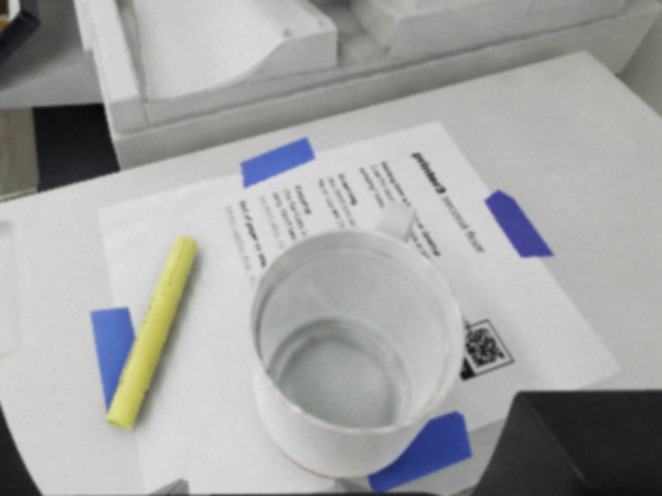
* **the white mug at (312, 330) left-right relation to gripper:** right
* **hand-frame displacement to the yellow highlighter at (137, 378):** left 7.0 cm, down 7.7 cm and forward 13.8 cm
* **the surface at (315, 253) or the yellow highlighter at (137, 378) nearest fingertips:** the surface at (315, 253)
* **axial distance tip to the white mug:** 15.1 cm
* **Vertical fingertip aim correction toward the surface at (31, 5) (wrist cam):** up
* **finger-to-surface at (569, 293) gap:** 28.2 cm
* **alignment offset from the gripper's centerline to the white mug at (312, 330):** right 2.8 cm and down 5.6 cm
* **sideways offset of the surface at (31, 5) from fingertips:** left 20.0 cm
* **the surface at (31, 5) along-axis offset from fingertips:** 38.5 cm
